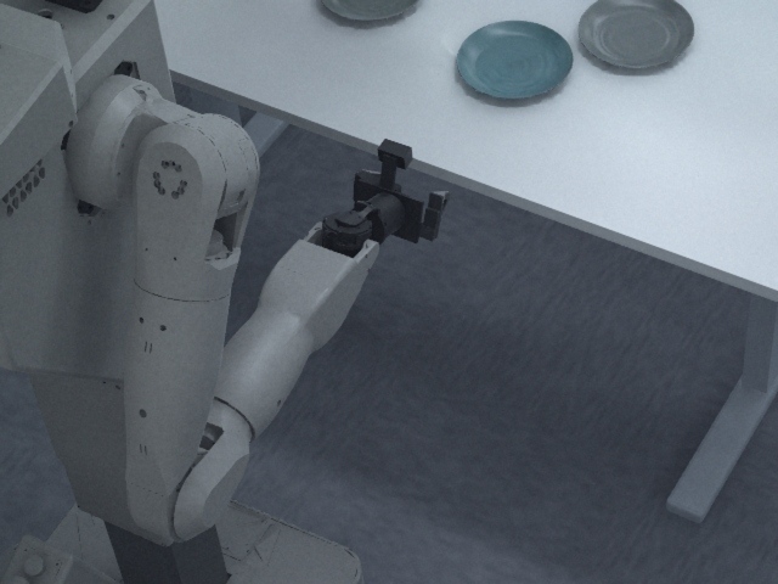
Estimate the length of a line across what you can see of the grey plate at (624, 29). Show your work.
Physical size ~ 18.3 cm
Edge pixels: (578, 34), (694, 34)
Apparent size = 694 - 578 = 116 px
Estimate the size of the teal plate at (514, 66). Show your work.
Physical size ~ 18.4 cm
Edge pixels: (457, 59), (573, 59)
Apparent size = 573 - 457 = 116 px
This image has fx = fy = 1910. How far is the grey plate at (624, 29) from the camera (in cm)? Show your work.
Depth = focal length * physical size / apparent size = 1910 * 18.3 / 116 = 301.3 cm
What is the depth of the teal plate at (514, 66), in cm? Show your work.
Depth = focal length * physical size / apparent size = 1910 * 18.4 / 116 = 303.0 cm
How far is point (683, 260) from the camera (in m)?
2.763
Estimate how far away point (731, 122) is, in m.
2.928
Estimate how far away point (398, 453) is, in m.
3.500
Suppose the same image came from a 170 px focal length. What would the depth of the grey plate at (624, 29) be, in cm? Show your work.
Depth = focal length * physical size / apparent size = 170 * 18.3 / 116 = 26.8 cm
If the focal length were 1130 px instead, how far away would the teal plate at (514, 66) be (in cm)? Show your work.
Depth = focal length * physical size / apparent size = 1130 * 18.4 / 116 = 179.2 cm
